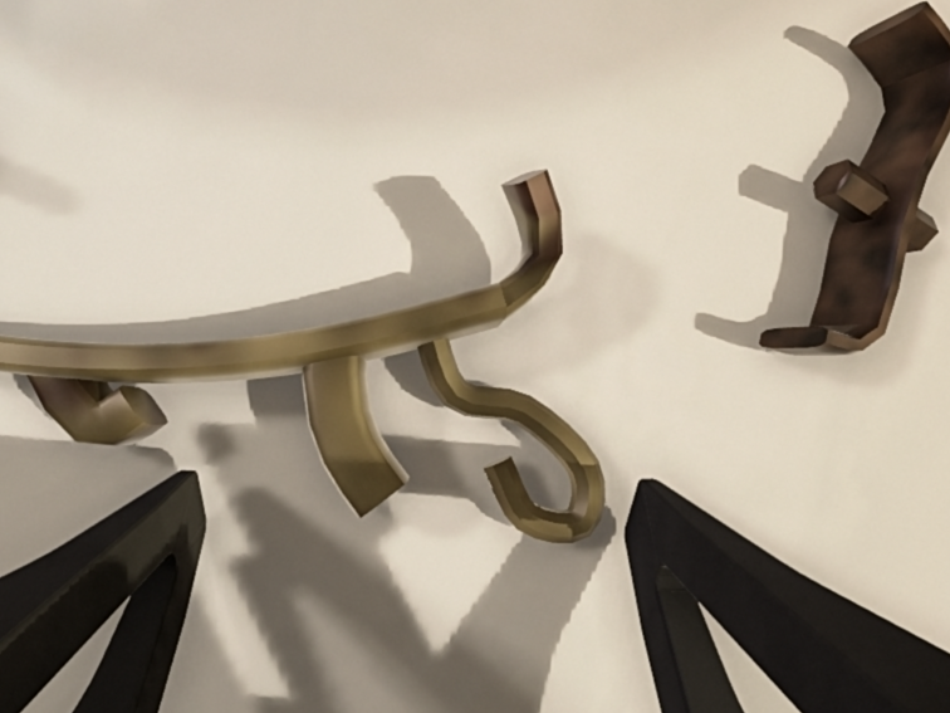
The side of the gripper that the dark brown bracket is on is the right.
To grasp the point at <860, 34>, the jaws have to slide right.
You point straight at the point at <905, 219> after moving 8.6 centimetres to the right and 4.5 centimetres up.
To be aimed dead at the dark brown bracket, I should move in my camera view up.
